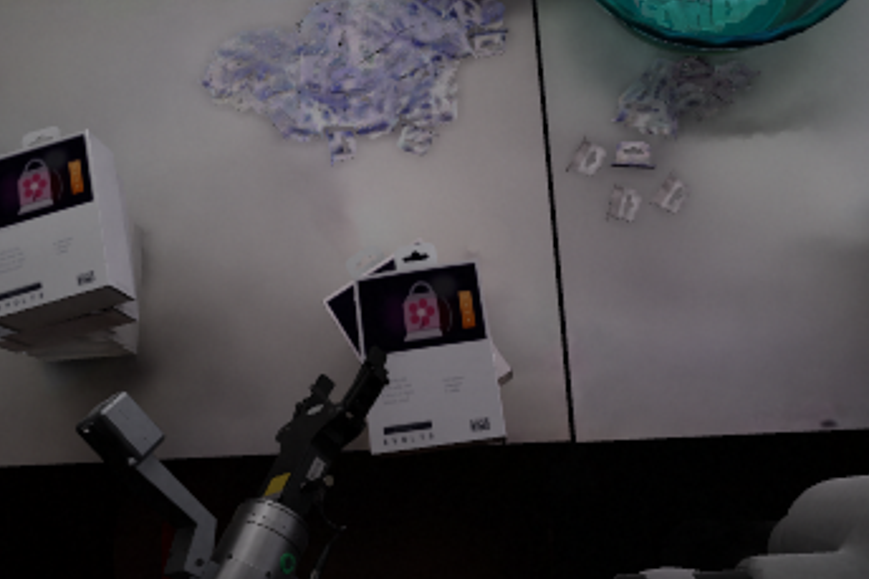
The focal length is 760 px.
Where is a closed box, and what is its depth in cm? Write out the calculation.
Position in the image: (440, 375)
Edge pixels: (411, 245), (439, 450)
Apparent span = √((439 - 411)² + (450 - 245)²) = 207 px
Actual span ≈ 19.6 cm
Depth = focal length × actual span / apparent span = 760 × 19.6 / 207 = 72.0 cm
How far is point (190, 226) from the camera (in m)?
0.959
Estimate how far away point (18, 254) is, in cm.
69.2
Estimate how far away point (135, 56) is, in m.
1.043
